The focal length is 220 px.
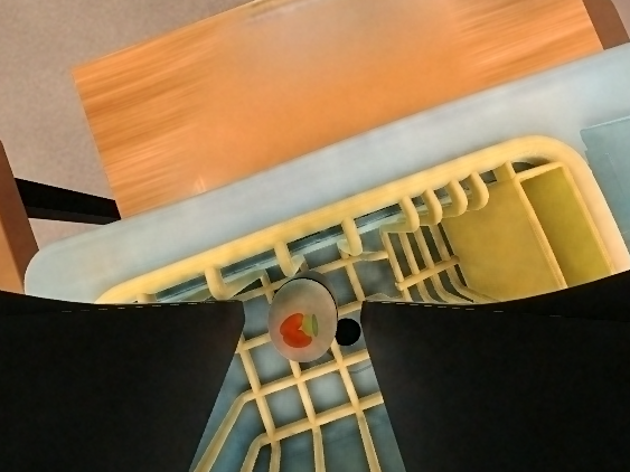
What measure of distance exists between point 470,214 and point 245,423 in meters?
0.168

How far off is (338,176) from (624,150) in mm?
97

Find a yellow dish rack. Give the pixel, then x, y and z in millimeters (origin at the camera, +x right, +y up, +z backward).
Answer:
(496, 226), at (71, 4, -91)

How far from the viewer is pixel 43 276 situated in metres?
0.083

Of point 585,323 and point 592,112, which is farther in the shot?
point 592,112

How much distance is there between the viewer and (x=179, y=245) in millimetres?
84

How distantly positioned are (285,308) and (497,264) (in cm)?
9.2

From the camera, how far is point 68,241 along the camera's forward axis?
0.276 feet

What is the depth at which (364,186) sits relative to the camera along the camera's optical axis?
0.281 ft

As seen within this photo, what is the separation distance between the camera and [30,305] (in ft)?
0.081

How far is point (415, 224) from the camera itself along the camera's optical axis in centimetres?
7.7

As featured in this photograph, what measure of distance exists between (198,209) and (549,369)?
0.315 ft

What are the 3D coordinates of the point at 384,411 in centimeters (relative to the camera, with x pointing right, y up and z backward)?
(4.1, -10.4, -13.5)

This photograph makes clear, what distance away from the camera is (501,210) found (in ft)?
0.282

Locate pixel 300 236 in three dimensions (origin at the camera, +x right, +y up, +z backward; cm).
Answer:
(-0.5, 0.0, -7.7)

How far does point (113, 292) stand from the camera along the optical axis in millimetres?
74

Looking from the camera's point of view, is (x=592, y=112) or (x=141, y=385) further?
(x=592, y=112)

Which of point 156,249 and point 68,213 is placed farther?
point 68,213
